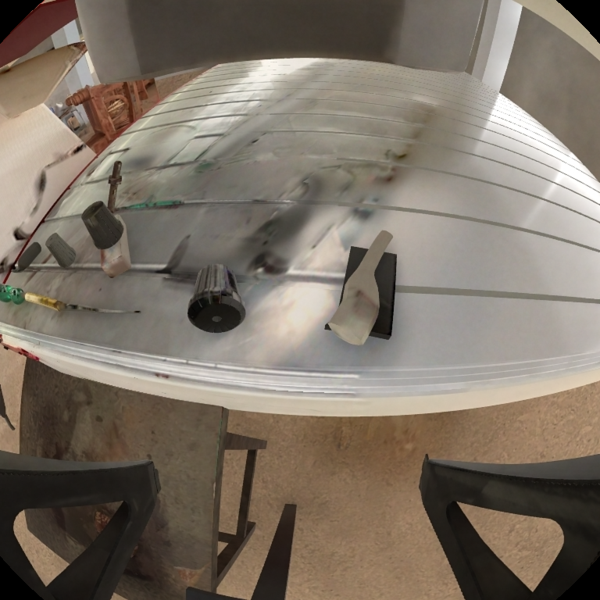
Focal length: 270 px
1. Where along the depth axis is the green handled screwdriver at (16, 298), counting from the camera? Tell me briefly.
Maybe 246mm.
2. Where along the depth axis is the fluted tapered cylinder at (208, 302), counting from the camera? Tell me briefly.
Maybe 207mm.
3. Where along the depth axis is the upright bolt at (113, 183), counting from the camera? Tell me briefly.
Maybe 317mm.
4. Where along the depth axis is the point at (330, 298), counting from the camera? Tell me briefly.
Maybe 266mm.
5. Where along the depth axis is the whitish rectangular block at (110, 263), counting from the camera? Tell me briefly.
Maybe 265mm.
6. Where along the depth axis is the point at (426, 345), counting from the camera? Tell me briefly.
Maybe 238mm.
